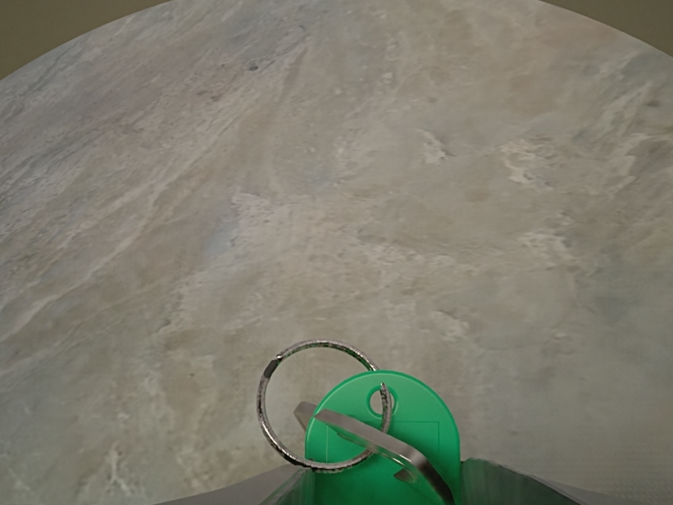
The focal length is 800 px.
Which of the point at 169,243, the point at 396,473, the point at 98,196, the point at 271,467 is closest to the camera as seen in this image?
the point at 396,473

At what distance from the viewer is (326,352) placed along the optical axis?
246 millimetres

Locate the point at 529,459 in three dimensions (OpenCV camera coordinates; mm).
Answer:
(48, 52, 196)

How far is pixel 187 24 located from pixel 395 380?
1.349 feet

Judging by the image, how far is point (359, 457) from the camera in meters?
0.107

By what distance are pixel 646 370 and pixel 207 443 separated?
125 mm

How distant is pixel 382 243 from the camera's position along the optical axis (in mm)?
276

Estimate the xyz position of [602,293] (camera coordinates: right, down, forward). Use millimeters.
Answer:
(76, 12, 227)

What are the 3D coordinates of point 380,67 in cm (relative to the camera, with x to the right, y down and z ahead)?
(2.0, -8.4, 36.6)

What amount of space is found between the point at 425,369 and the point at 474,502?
12.9 cm

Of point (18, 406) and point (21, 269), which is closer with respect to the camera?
point (18, 406)

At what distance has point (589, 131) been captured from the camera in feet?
0.928

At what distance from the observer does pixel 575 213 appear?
10.03 inches

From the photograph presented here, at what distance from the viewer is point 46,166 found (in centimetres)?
40.5

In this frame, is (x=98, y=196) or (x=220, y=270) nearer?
(x=220, y=270)

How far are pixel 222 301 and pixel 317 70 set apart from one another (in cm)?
14.9

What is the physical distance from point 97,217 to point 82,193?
0.087 feet

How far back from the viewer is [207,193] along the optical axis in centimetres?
33.6

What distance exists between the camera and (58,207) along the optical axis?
0.370 m

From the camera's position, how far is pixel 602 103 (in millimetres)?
292

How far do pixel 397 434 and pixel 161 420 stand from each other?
6.04 inches

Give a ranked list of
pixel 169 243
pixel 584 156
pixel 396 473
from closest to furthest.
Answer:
pixel 396 473 < pixel 584 156 < pixel 169 243

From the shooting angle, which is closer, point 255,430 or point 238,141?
point 255,430
